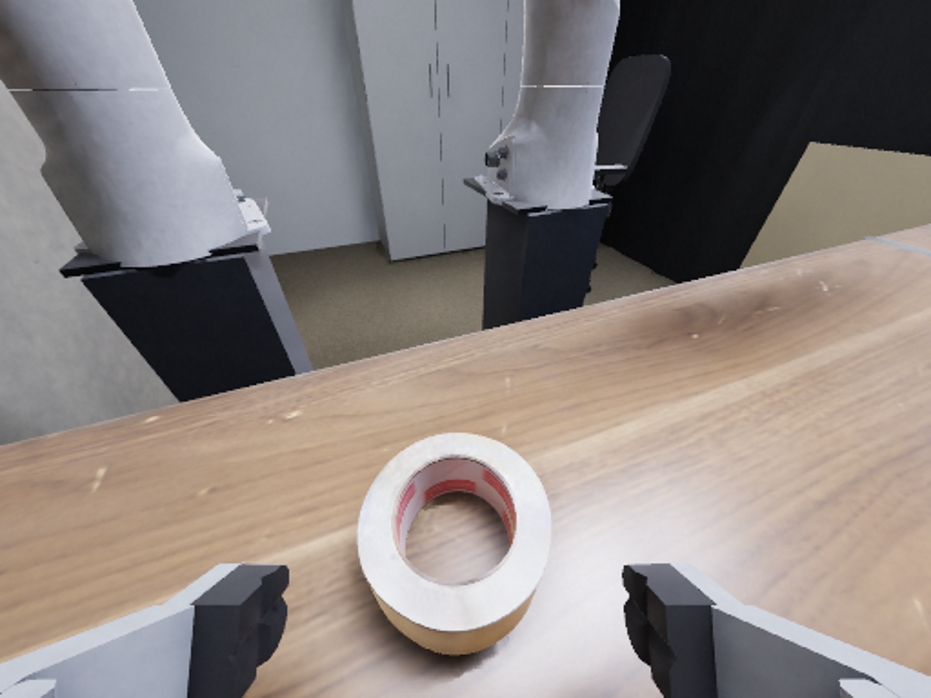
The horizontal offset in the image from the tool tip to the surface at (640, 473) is 8.6 cm right.
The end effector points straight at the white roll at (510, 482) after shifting 1.9 cm right and 1.3 cm up.
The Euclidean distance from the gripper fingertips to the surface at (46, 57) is 44.7 cm.
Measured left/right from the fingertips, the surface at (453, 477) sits 0.3 cm left.
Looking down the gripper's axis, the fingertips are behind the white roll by 4.4 cm.
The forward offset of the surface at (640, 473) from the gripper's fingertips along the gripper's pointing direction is 7.8 cm.
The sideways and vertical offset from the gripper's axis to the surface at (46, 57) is 31.0 cm left and 29.2 cm up.
